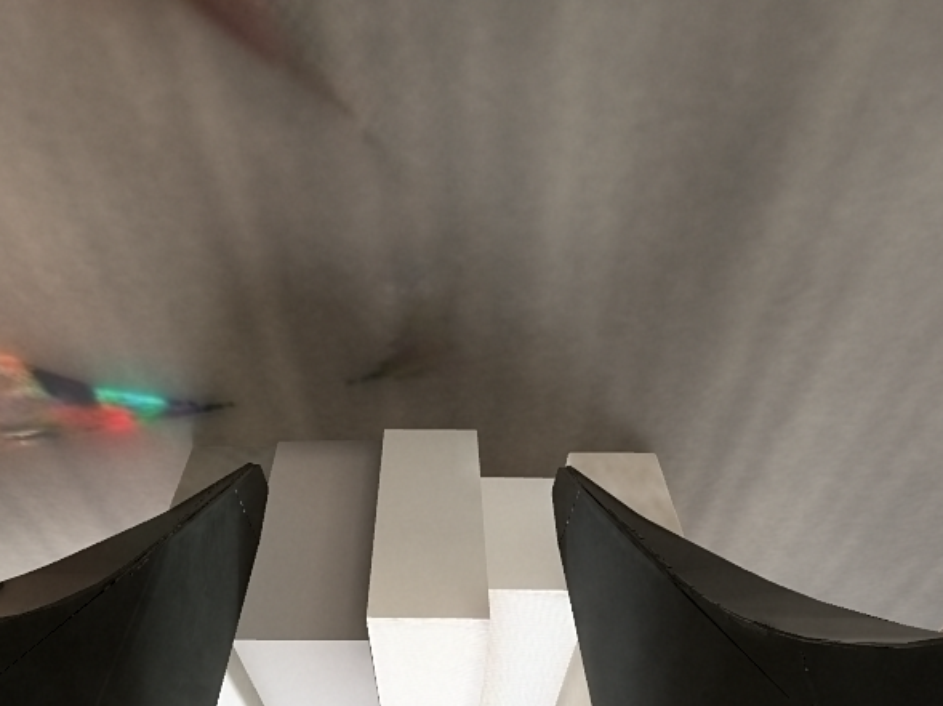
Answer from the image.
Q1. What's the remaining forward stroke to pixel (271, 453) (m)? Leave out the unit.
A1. 0.015

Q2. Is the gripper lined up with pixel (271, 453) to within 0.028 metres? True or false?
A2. false

